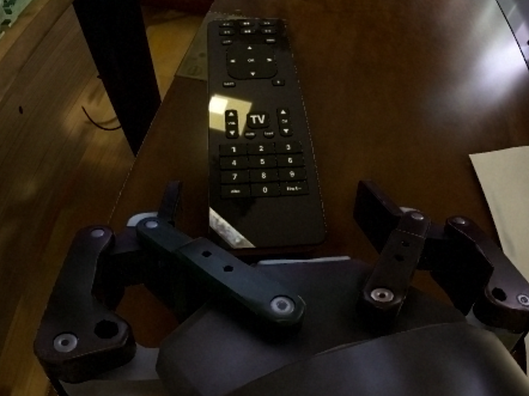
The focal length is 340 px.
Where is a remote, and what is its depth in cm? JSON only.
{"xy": [265, 169], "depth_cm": 16.7}
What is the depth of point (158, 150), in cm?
20.7
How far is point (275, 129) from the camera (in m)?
0.178
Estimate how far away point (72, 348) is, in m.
0.062
